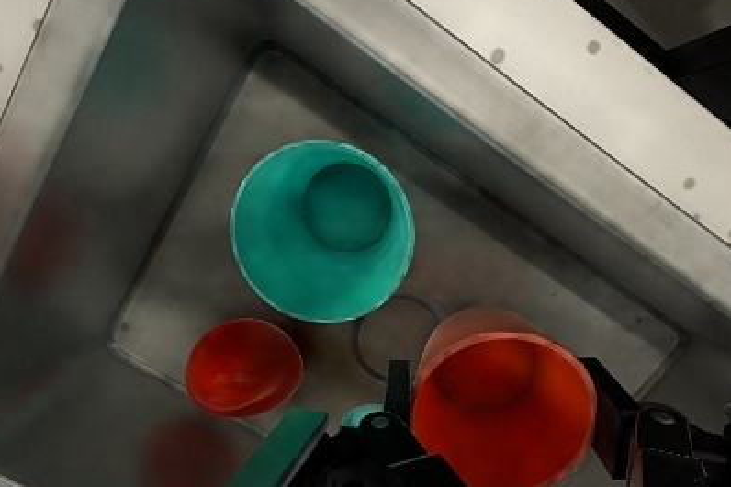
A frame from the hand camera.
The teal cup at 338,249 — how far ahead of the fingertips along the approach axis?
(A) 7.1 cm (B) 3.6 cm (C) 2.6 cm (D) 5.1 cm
B
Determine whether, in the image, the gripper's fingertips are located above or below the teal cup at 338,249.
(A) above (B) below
B
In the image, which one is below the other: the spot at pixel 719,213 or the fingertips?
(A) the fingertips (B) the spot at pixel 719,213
A
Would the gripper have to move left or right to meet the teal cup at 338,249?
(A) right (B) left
B
